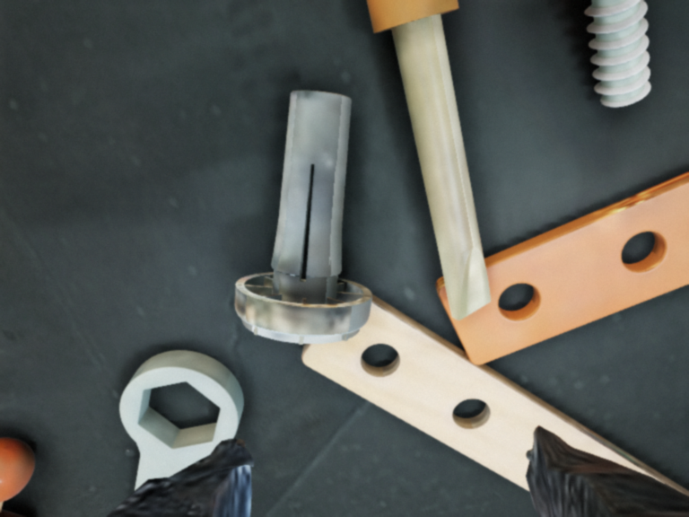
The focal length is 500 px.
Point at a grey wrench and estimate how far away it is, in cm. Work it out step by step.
Pixel: (217, 382)
Endpoints: (126, 430), (240, 385)
Size in the image = √((240 − 126)² + (430 − 385)²) = 123 px
True size ≈ 3.9 cm
Distance = focal length × true size ÷ size in the image = 500 × 3.9 ÷ 123 = 15.9 cm
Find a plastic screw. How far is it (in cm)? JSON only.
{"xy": [620, 20], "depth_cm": 10.9}
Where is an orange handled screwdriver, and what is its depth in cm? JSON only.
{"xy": [470, 269], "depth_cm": 13.2}
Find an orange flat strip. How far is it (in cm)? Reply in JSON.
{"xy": [586, 263], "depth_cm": 14.1}
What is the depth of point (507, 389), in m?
0.16
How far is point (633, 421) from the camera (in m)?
0.17
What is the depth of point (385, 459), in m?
0.18
